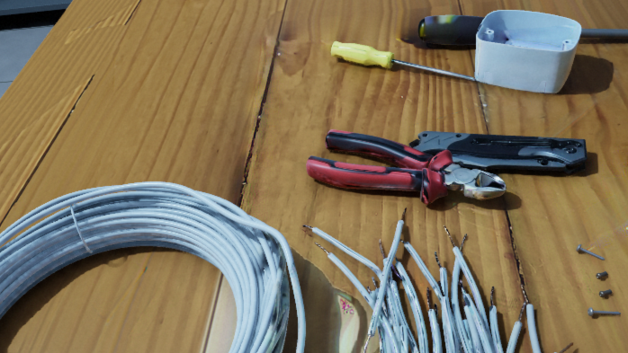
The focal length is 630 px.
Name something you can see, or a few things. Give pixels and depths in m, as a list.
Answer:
- diagonal cutters [442,177]: 0.481 m
- folding knife [492,157]: 0.504 m
- white socket housing box [519,37]: 0.624 m

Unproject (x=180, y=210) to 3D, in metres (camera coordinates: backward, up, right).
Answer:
(-0.460, -0.025, -0.099)

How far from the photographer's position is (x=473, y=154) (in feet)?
1.667

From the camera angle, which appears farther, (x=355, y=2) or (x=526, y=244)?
(x=355, y=2)

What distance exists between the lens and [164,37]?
0.759 meters

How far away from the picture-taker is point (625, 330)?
38.2cm

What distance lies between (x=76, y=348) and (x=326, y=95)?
13.04 inches

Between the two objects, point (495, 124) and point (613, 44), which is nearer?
point (495, 124)

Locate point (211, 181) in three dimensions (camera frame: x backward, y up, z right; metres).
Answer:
(-0.535, -0.005, -0.087)

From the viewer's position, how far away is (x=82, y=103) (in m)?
0.660

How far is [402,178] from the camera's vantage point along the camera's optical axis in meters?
0.484

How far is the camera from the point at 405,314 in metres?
0.407

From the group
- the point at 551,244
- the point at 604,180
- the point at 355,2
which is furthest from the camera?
the point at 355,2

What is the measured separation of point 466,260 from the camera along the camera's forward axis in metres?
0.437

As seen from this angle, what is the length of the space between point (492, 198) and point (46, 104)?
47.3 cm

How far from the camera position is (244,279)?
0.404 metres

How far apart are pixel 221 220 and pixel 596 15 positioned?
1.549 feet

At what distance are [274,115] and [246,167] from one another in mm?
79
